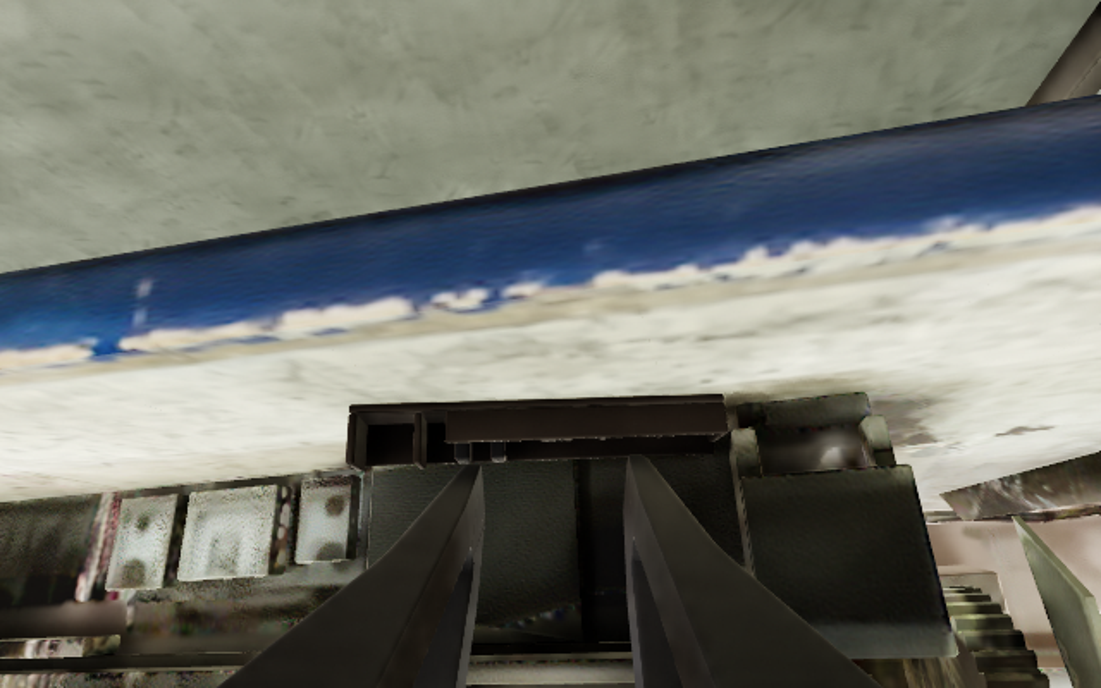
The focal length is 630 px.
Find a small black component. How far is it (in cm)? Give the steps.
Location: (541, 436)
Edges: (347, 437), (727, 426)
Apparent size = sqrt((727 - 347)^2 + (437 - 426)^2) = 380 px
Real size: about 6.4 cm
Depth = focal length * real size / apparent size = 630 * 6.4 / 380 = 10.6 cm
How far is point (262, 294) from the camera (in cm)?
7.6
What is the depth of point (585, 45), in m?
0.155
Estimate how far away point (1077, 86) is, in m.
0.166
